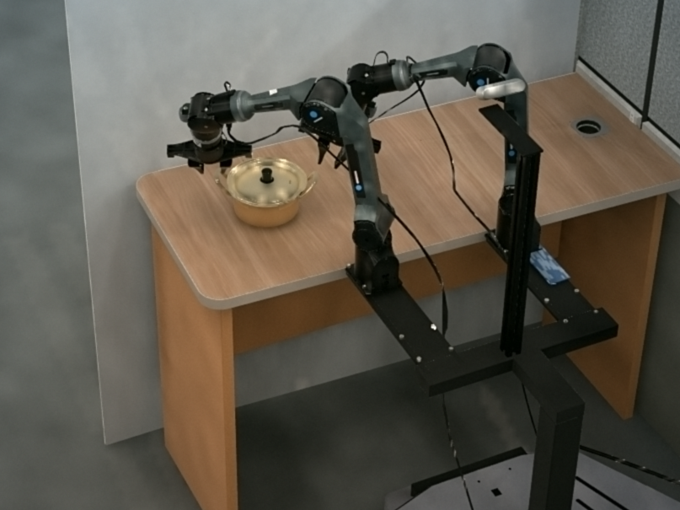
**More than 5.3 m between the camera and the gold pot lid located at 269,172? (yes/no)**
no

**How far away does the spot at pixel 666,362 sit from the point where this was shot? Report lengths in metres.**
Depth: 4.21 m.

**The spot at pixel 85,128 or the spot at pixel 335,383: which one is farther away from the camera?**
Looks like the spot at pixel 335,383.

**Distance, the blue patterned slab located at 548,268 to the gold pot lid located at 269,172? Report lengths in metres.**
Roughly 0.59 m in a straight line.

